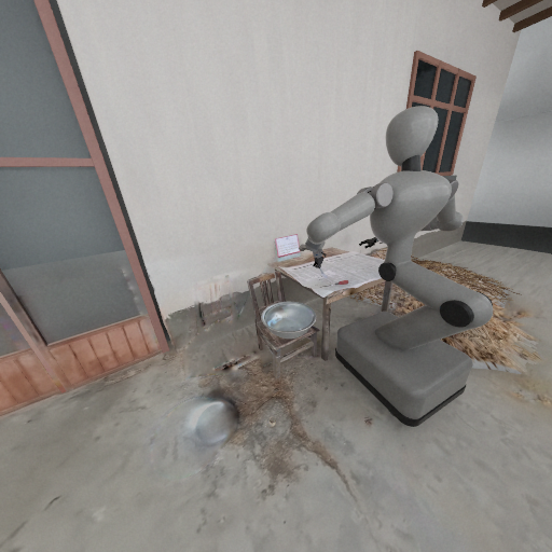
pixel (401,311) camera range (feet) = 6
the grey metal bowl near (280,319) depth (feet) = 5
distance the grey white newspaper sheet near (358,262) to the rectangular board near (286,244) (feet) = 2
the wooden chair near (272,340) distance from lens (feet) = 4
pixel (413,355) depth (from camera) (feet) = 4
